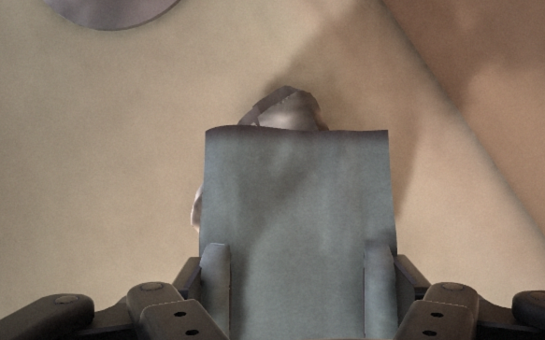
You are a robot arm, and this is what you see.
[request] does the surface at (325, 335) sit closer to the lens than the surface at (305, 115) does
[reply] yes
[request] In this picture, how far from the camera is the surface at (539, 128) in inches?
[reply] approximately 8.8 inches
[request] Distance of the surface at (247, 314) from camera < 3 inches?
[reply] no
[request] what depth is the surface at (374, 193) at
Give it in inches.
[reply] approximately 6.3 inches
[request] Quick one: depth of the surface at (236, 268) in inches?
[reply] approximately 6.1 inches
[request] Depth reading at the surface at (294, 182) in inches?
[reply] approximately 6.3 inches
